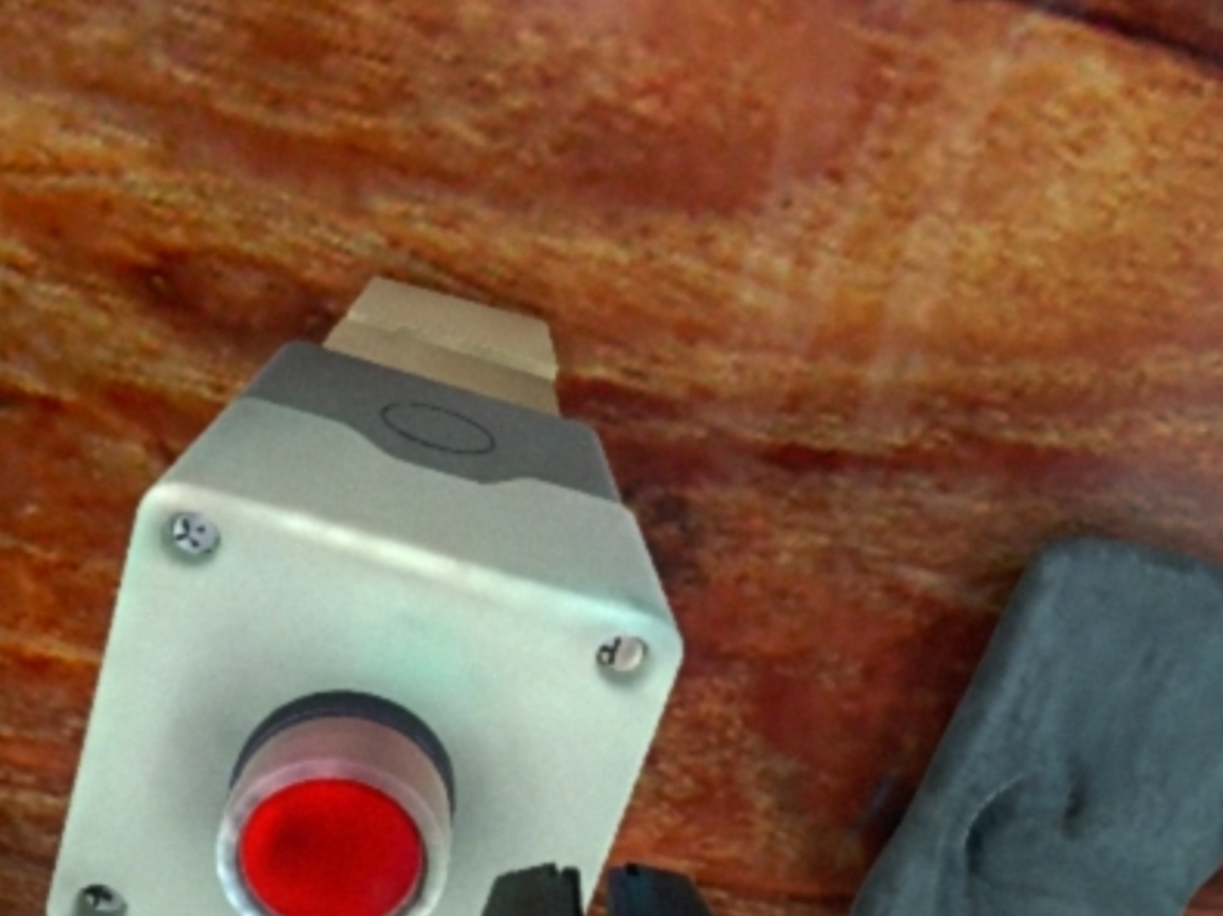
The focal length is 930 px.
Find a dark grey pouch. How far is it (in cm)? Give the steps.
Pixel: (1193, 700)
Opposite edges: (953, 719), (1214, 869)
Size in pixels = √((1214 − 953)² + (869 − 719)²) = 301 px
True size ≈ 11.1 cm
Depth = focal length × true size / size in pixels = 930 × 11.1 / 301 = 34.3 cm
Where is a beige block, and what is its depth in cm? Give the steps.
Pixel: (386, 299)
Opposite edges: (360, 295), (552, 351)
Size in pixels = √((552 − 360)² + (351 − 295)²) = 200 px
True size ≈ 5.9 cm
Depth = focal length × true size / size in pixels = 930 × 5.9 / 200 = 27.4 cm
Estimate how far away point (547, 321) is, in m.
0.314
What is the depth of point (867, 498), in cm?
32.7
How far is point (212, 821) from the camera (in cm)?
12.6
